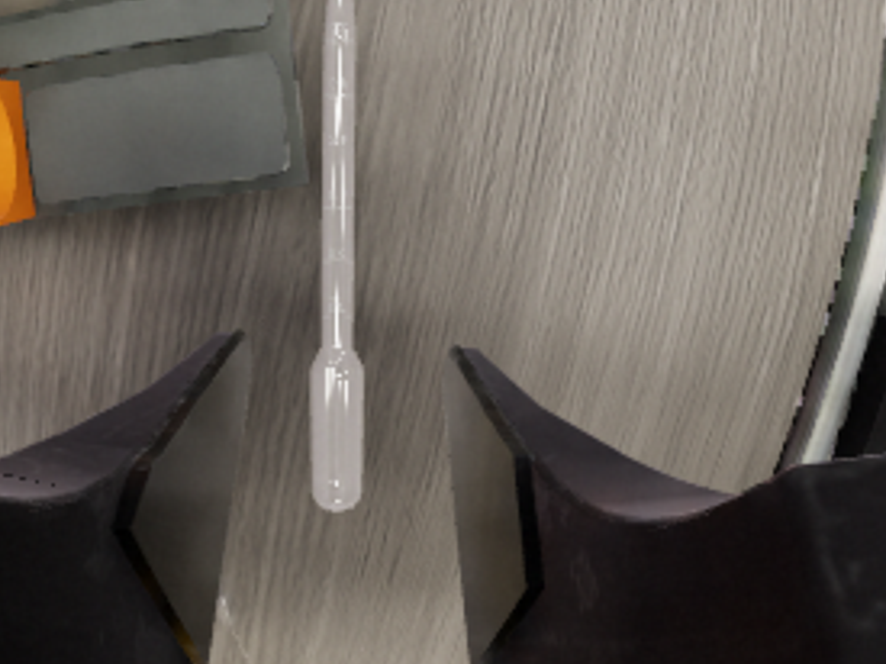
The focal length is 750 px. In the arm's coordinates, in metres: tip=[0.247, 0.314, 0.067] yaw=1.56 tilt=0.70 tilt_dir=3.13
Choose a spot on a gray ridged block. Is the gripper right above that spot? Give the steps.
Gray ridged block: at (101, 53)
Spot straight below the gripper: (346, 302)
Error right in the image: about -0.057 m
Error up in the image: about 0.054 m
Image right, in the arm's axes = (cos(yaw), sin(yaw)) = (cos(1.56), sin(1.56)) = (0.011, 1.000)
Image up, in the arm's axes = (-sin(yaw), cos(yaw)) = (-1.000, 0.011)
Move = error right * image right + error up * image up = -0.057 * (0.011, 1.000) + 0.054 * (-1.000, 0.011) = (-0.055, -0.056) m
Target = tip + move = (0.247, 0.314) + (-0.055, -0.056) = (0.192, 0.258) m
Distance to move = sqrt((-0.055)^2 + (-0.056)^2) = 0.078 m
Lined up (within 0.02 m)? 0.078 >= 0.02, so no
